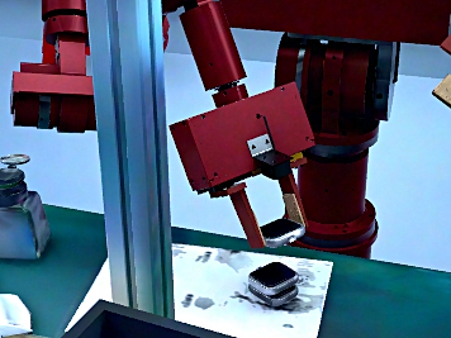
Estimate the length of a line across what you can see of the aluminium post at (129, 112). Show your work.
True size ≈ 5.6 cm
Opposite edges: (96, 115), (165, 109)
Apparent size = sqrt((165 - 96)^2 + (115 - 109)^2) = 69 px
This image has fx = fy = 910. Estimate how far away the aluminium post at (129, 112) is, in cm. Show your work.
Depth = focal length * true size / apparent size = 910 * 5.6 / 69 = 73.9 cm
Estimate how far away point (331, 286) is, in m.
1.070
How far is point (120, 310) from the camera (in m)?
0.477
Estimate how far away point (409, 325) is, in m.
1.008
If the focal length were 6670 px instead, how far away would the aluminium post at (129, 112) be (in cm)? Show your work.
Depth = focal length * true size / apparent size = 6670 * 5.6 / 69 = 541.3 cm
